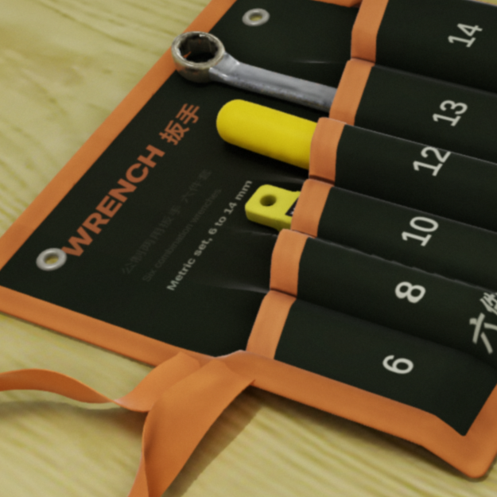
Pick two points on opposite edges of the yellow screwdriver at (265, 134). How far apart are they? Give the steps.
Actual size ≈ 1.7 cm
Endpoints: (259, 153), (274, 109)
Size in the image = sqrt((274 - 259)^2 + (153 - 109)^2) = 46 px
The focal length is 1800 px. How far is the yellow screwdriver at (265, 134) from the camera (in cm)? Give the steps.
Distance = focal length * actual size / size in the image = 1800 * 1.7 / 46 = 66.5 cm
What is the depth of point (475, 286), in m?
0.59
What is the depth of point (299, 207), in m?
0.63
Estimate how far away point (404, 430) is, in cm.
55.6
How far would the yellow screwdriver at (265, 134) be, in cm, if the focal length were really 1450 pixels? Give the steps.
Distance = focal length * actual size / size in the image = 1450 * 1.7 / 46 = 53.6 cm
